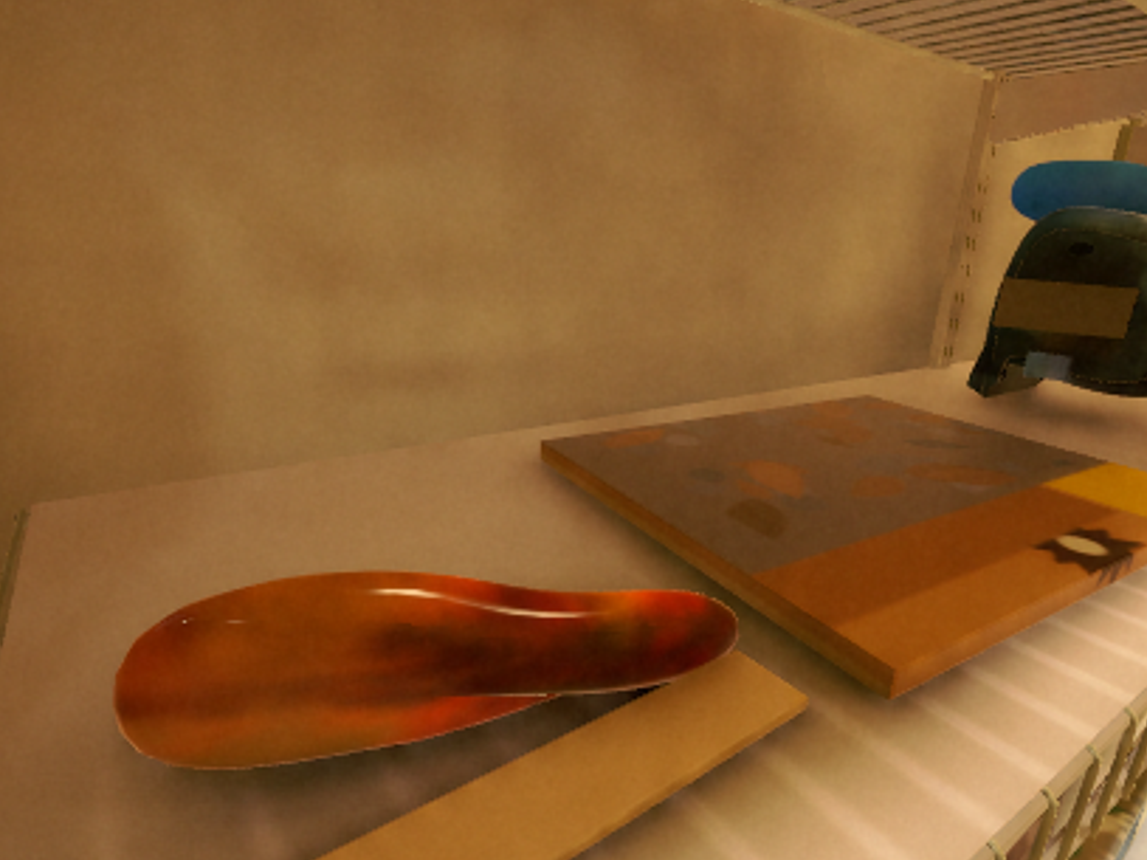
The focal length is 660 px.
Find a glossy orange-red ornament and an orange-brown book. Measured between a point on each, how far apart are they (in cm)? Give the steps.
Glossy orange-red ornament: pixel (280, 633), depth ≈ 12.3 cm
Orange-brown book: pixel (968, 539), depth ≈ 25.2 cm
Difference in the image plane ≈ 19.5 cm
Depth difference = 25.2 − 12.3 = 12.9 cm
Straight-line distance = √(difference in the image plane² + depth difference²) = √(19.5² + 12.9²) = 23.4 cm
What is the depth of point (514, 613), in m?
0.15
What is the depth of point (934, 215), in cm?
58.8
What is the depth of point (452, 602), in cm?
14.3
